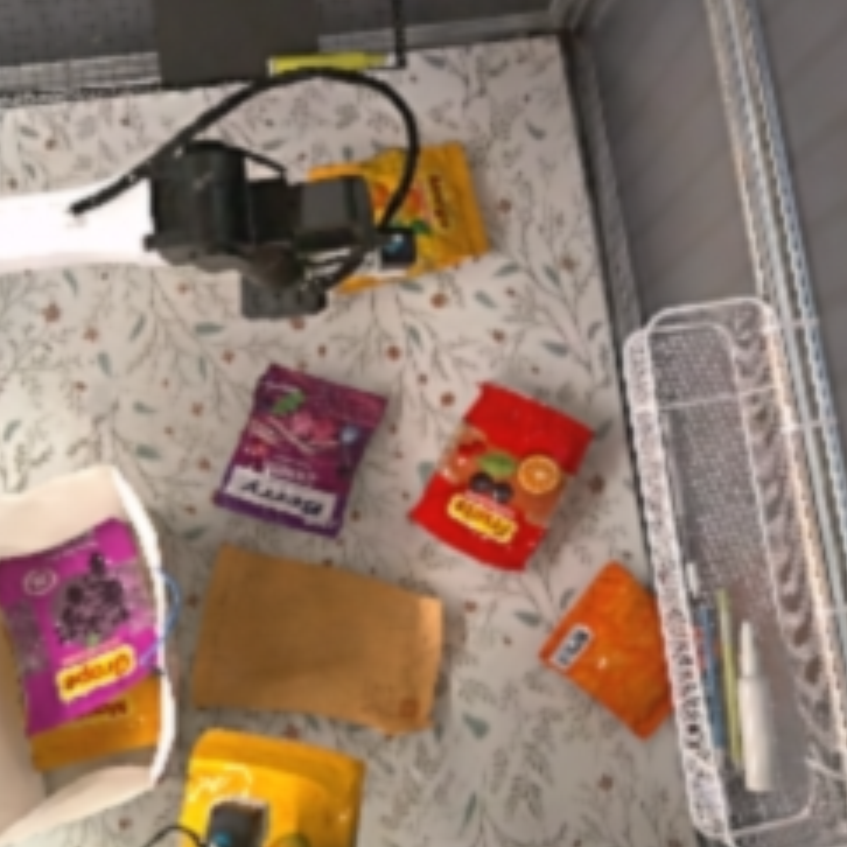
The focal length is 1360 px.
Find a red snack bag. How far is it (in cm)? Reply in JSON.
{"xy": [502, 474], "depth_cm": 136.5}
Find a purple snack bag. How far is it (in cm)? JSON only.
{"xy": [264, 474], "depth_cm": 137.0}
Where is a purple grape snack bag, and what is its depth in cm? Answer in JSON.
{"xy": [75, 663], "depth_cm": 122.4}
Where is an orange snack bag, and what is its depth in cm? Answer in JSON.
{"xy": [621, 624], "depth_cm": 137.5}
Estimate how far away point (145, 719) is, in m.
1.290
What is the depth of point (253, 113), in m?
1.465
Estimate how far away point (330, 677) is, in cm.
133.6
